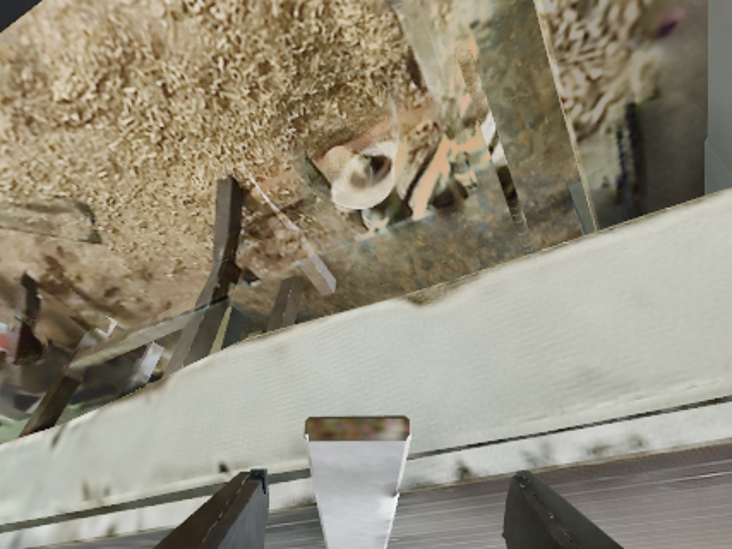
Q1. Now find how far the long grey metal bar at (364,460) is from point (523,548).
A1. The segment joining point (523,548) and the long grey metal bar at (364,460) has a length of 33 mm.

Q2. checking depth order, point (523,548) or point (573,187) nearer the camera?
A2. Looking at point (523,548) and point (573,187), what sits nearer the lens is point (523,548).

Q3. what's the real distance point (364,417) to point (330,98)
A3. Taking depth into account, point (364,417) and point (330,98) are 1012 mm apart.

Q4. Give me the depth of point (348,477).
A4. The depth of point (348,477) is 103 mm.

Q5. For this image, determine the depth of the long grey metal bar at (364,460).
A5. The camera is separated from the long grey metal bar at (364,460) by 95 mm.

